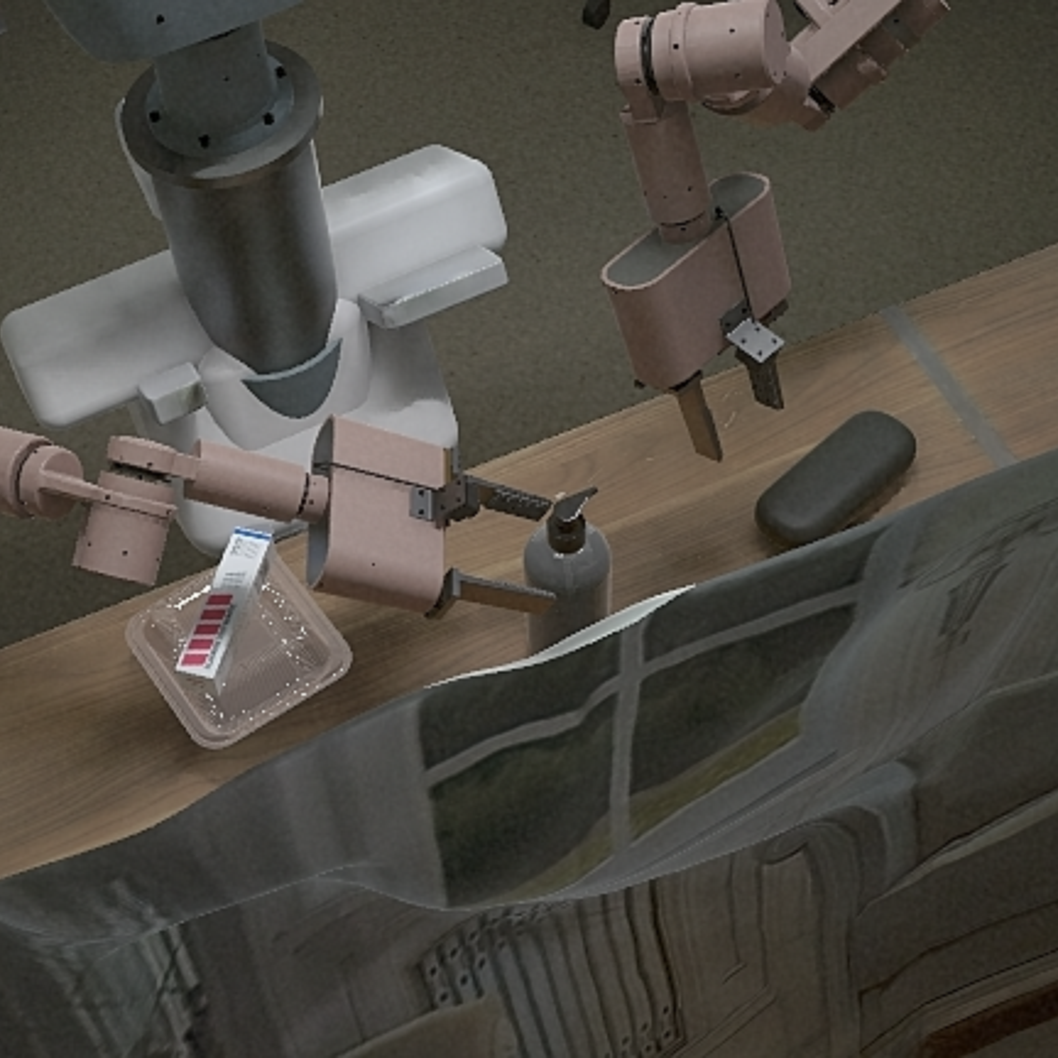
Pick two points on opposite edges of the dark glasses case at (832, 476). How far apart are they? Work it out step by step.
True size ≈ 7.0 cm
Edge pixels: (809, 450), (862, 511)
Apparent size = √((862 − 809)² + (511 − 450)²) = 81 px
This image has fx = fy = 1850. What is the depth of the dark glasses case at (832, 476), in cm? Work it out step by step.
Distance from the camera = focal length × true size / apparent size = 1850 × 7.0 / 81 = 159.9 cm
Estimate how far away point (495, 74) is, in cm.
324.9
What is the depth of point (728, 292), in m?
1.374
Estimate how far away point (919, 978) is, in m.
1.092
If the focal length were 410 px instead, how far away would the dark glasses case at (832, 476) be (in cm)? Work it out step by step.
Distance from the camera = focal length × true size / apparent size = 410 × 7.0 / 81 = 35.4 cm
